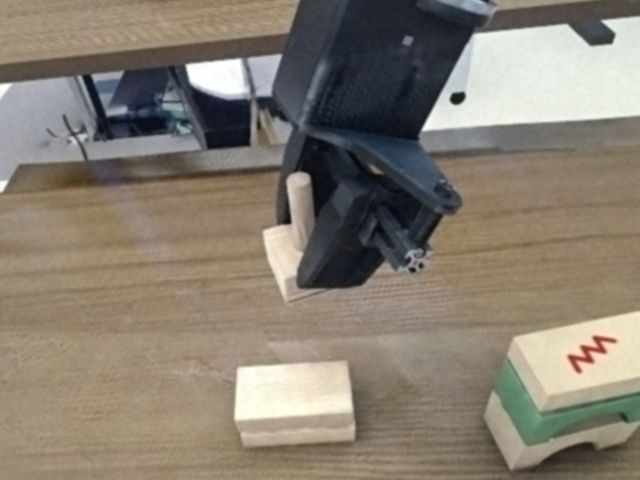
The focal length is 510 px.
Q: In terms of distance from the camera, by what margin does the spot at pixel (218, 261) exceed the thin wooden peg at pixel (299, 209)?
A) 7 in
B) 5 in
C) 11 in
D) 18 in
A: A
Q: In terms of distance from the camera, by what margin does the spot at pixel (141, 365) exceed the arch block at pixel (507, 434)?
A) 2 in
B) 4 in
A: A
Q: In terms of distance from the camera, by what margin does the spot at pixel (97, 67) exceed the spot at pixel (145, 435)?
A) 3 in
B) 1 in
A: A
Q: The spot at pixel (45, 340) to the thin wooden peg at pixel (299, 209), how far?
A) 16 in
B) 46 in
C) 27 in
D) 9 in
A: D
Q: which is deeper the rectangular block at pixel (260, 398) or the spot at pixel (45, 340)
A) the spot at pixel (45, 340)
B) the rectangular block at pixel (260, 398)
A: A
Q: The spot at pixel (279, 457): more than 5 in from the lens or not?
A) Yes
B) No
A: A
